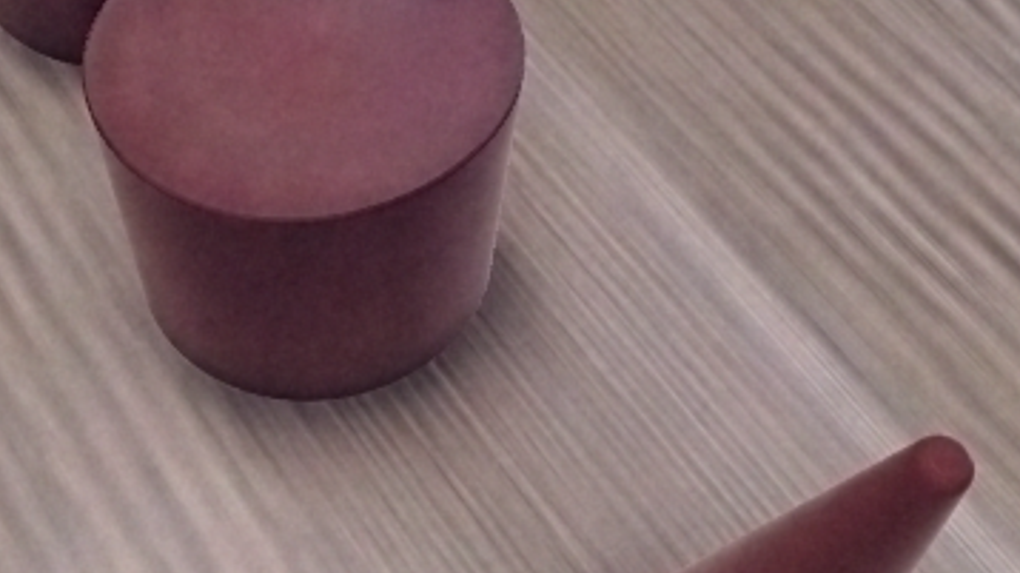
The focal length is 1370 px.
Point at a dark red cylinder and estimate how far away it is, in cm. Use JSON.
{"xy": [337, 186], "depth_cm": 12.0}
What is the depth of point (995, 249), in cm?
16.7
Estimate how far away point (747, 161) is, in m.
0.172
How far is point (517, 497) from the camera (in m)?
0.149
